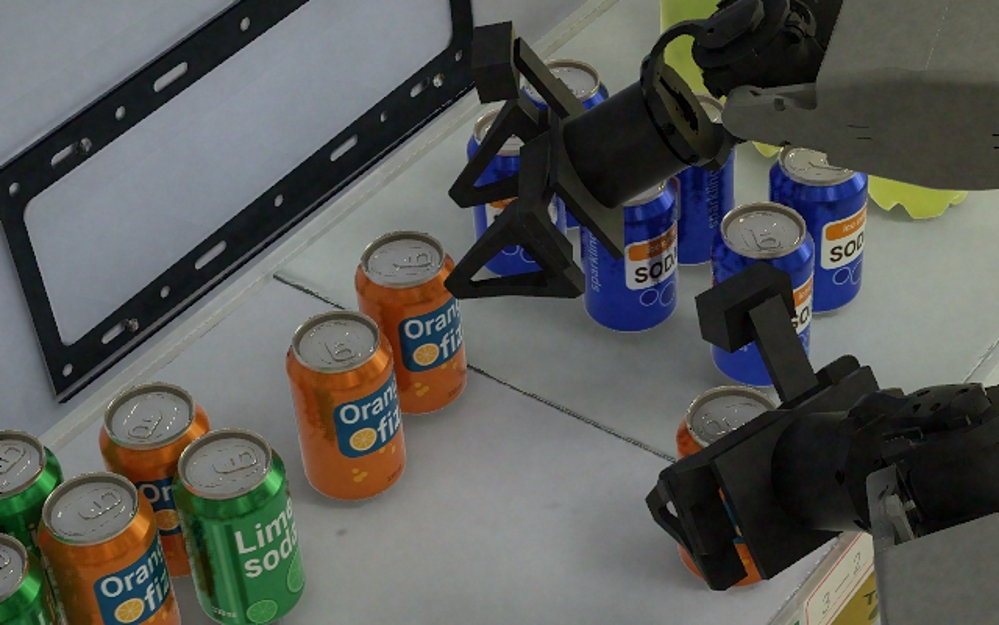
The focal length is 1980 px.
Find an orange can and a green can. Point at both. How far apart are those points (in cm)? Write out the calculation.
Orange can: at (337, 430), depth ≈ 121.3 cm
Green can: at (209, 488), depth ≈ 112.3 cm
Offset in the image plane ≈ 7.1 cm
Depth offset = 121.3 − 112.3 = 9.0 cm
Total distance = √(offset in the image plane² + depth offset²) = √(7.1² + 9.0²) = 11.5 cm
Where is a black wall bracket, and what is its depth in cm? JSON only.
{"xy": [33, 161], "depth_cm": 127.1}
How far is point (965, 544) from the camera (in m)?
0.804
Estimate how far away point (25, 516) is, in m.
1.134
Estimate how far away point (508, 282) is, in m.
1.145
